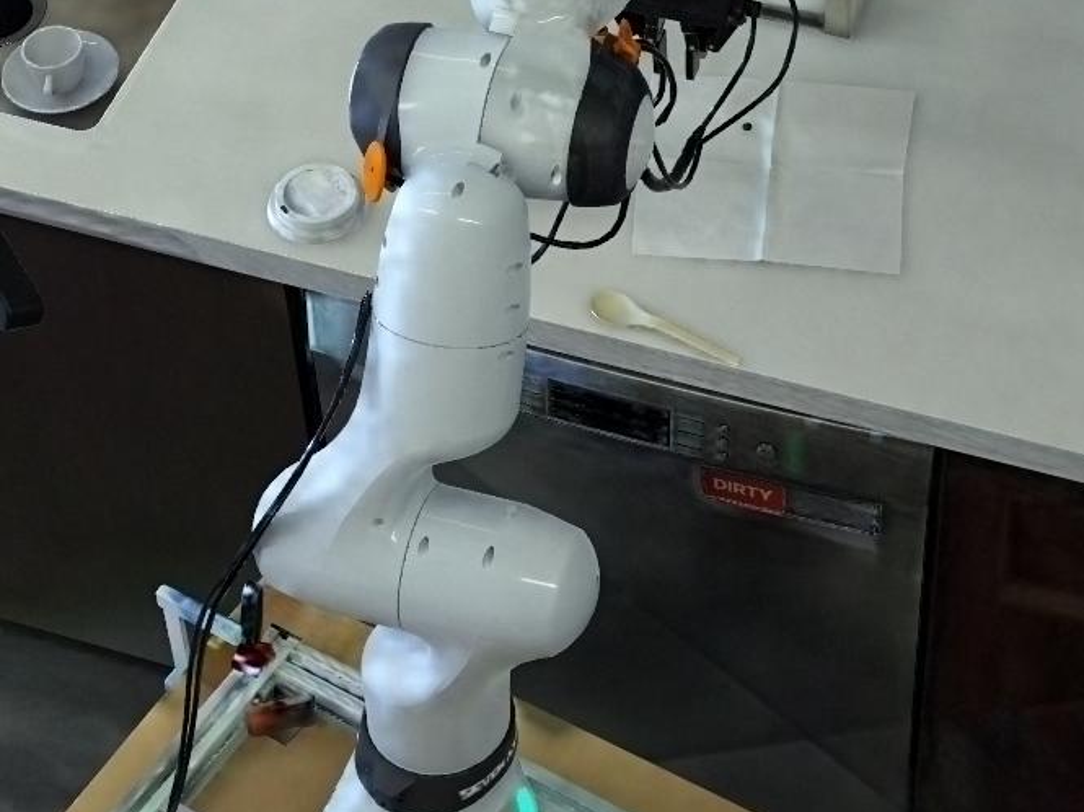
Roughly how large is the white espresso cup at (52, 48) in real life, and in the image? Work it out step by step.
Physical span ≈ 7.0 cm
Endpoints: (42, 27), (72, 88)
Span in the image = √((72 - 42)² + (88 - 27)²) = 68 px
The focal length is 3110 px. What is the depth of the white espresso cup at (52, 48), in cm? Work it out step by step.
Depth = focal length · physical span / span in the image = 3110 · 7.0 / 68 = 320.1 cm
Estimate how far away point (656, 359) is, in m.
2.730
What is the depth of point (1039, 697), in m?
2.920
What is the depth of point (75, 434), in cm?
315.3
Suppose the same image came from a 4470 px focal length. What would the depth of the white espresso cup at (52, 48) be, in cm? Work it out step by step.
Depth = focal length · physical span / span in the image = 4470 · 7.0 / 68 = 460.1 cm
